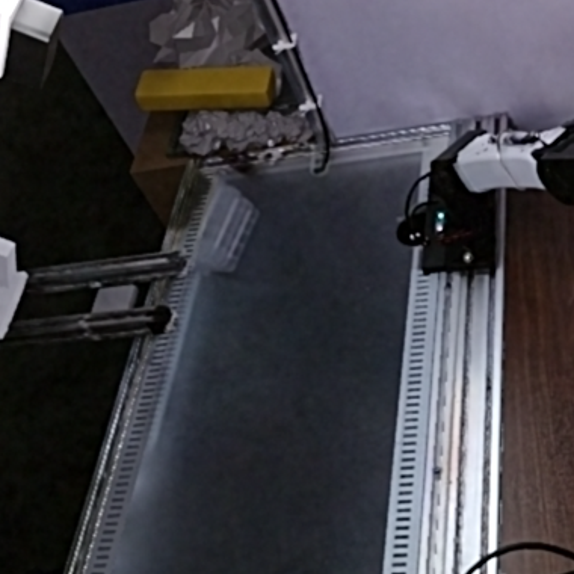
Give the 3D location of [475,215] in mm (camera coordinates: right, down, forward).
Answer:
(257, -98, 1321)

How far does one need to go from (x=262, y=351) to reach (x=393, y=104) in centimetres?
45.4

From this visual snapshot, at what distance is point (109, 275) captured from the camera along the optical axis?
5.008 ft

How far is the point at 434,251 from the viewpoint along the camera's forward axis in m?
1.341

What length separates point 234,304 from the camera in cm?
142.9

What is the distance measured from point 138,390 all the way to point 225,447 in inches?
7.29

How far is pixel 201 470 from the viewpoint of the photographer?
49.55 inches

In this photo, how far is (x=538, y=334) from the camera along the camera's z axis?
120.9 centimetres

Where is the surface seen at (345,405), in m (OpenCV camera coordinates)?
(0.075, 0.152, 1.244)

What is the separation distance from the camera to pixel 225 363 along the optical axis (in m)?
1.362

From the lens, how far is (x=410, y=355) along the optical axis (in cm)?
125.8

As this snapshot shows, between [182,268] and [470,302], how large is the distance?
17.67 inches

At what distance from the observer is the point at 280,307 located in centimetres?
139.4

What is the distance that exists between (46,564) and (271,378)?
114.7 centimetres
